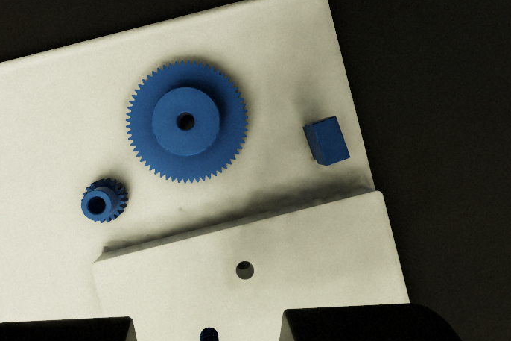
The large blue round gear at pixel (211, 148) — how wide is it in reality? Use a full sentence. In reality, the large blue round gear at pixel (211, 148) is 58 millimetres wide.
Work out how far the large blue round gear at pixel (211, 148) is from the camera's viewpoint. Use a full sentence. Relative to the camera, the large blue round gear at pixel (211, 148) sits at a depth of 188 millimetres.
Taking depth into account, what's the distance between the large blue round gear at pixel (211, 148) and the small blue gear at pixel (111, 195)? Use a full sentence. A string stretched from the large blue round gear at pixel (211, 148) to the small blue gear at pixel (111, 195) would measure 54 millimetres.
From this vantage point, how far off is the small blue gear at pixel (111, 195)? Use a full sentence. The z-distance from the camera to the small blue gear at pixel (111, 195) is 181 millimetres.
